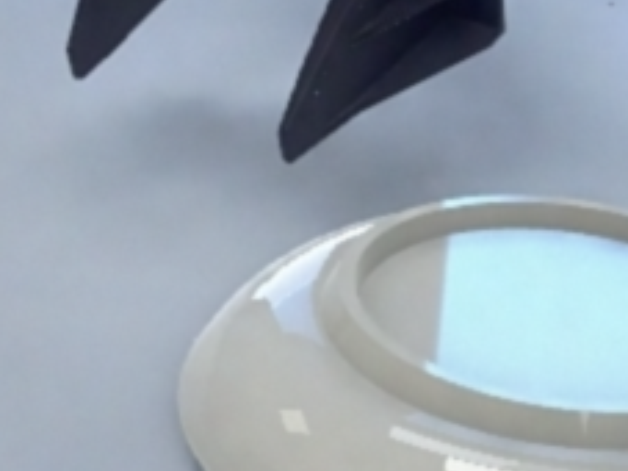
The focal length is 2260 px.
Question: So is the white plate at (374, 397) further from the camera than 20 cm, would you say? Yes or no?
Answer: Yes.

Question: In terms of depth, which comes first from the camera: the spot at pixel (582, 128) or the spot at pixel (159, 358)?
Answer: spot at pixel (159, 358)

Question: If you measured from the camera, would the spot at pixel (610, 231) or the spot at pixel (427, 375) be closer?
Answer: spot at pixel (427, 375)

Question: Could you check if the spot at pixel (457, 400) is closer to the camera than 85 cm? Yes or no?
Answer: Yes.

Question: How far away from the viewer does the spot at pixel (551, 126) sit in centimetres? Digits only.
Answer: 73.9

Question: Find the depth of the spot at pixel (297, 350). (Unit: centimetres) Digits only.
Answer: 53.9

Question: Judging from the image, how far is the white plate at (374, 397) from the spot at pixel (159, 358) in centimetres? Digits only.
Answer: 8.4

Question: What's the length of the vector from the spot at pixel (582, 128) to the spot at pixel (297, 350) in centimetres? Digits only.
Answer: 22.9

